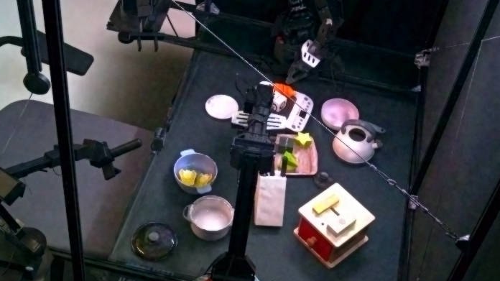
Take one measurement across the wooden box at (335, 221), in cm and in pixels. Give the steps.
Real size ≈ 18.5 cm
Opposite edges: (308, 249), (357, 200)
Size in pixels = √((357 - 308)² + (249 - 200)²) = 69 px
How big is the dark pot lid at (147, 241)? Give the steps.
Real size ≈ 11.8 cm
Opposite edges: (131, 241), (177, 241)
Size in pixels = 177 - 131 = 46 px
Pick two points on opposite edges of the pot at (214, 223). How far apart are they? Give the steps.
Real size ≈ 12.2 cm
Opposite edges: (198, 198), (224, 236)
Size in pixels = √((224 - 198)² + (236 - 198)²) = 46 px
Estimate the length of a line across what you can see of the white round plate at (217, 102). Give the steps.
Real size ≈ 10.0 cm
Opposite edges: (205, 107), (238, 107)
Size in pixels = 238 - 205 = 33 px
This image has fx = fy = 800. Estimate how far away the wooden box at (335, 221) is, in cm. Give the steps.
Distance = focal length · real size / size in pixels = 800 · 18.5 / 69 = 214.5 cm
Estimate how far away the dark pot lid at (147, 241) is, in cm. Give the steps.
Distance = focal length · real size / size in pixels = 800 · 11.8 / 46 = 205.2 cm
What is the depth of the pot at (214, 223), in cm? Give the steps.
Distance = focal length · real size / size in pixels = 800 · 12.2 / 46 = 212.2 cm
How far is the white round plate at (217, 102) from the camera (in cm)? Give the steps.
Distance = focal length · real size / size in pixels = 800 · 10.0 / 33 = 242.4 cm
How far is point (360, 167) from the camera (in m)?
2.38
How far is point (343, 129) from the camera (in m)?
2.35
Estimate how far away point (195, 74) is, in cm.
253.4
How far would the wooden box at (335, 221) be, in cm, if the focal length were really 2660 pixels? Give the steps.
Distance = focal length · real size / size in pixels = 2660 · 18.5 / 69 = 713.2 cm
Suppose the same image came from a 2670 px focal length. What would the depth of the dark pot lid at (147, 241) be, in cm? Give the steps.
Distance = focal length · real size / size in pixels = 2670 · 11.8 / 46 = 684.9 cm
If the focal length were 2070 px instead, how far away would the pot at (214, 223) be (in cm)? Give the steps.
Distance = focal length · real size / size in pixels = 2070 · 12.2 / 46 = 549.0 cm
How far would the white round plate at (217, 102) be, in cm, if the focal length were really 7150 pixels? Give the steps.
Distance = focal length · real size / size in pixels = 7150 · 10.0 / 33 = 2166.7 cm
